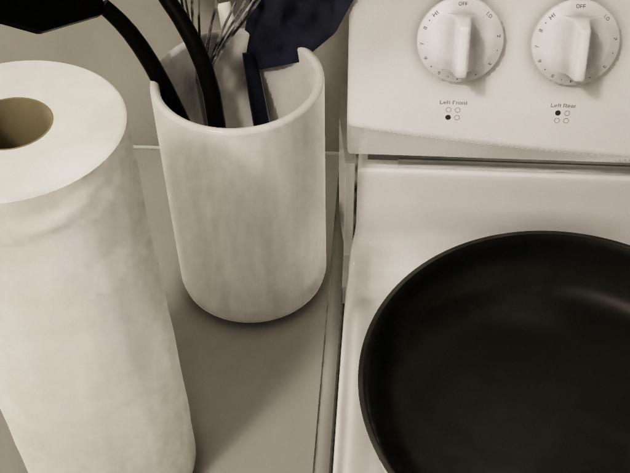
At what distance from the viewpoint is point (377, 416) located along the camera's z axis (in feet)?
2.13

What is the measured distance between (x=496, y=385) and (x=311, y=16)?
0.28m

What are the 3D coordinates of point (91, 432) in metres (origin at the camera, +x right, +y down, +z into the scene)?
(-0.123, 0.108, 0.540)

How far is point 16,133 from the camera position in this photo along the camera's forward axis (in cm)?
47.9

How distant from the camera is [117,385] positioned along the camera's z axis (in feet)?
1.71

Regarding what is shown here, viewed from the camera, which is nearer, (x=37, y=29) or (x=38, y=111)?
(x=38, y=111)

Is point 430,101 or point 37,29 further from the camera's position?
point 430,101

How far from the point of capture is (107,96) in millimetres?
465

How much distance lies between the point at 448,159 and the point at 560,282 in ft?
0.41

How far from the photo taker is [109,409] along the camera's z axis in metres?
0.53

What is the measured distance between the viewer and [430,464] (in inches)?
25.08

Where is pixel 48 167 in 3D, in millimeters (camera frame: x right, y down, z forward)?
(-117, -30, 429)

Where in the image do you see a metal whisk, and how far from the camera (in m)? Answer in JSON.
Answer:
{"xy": [231, 35], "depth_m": 0.645}

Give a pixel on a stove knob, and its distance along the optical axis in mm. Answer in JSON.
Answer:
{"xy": [584, 32], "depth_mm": 591}

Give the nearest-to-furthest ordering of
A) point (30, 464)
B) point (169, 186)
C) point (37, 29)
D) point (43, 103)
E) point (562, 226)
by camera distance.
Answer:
point (43, 103), point (37, 29), point (30, 464), point (169, 186), point (562, 226)

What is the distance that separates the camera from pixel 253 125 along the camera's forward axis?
70.5 cm

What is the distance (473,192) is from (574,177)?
0.07m

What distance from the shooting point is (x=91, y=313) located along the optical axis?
478 mm

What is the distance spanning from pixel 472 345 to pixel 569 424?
0.09 metres
